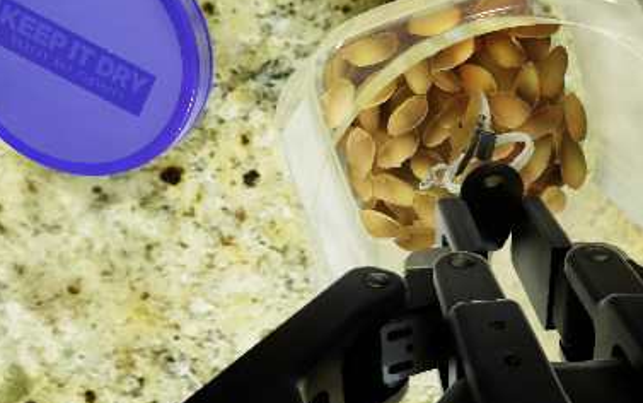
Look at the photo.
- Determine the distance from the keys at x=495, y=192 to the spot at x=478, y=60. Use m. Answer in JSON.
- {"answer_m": 0.119}
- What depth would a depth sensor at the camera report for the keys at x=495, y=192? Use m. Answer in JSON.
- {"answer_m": 0.156}
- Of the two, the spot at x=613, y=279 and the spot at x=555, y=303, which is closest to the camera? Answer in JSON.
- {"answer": "spot at x=613, y=279"}
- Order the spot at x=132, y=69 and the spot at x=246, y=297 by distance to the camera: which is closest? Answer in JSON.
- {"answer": "spot at x=132, y=69"}
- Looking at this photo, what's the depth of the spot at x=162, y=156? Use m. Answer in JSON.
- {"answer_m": 0.317}
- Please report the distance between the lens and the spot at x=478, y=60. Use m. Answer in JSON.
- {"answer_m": 0.256}
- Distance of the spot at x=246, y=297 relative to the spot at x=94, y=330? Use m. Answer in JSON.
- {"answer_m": 0.092}
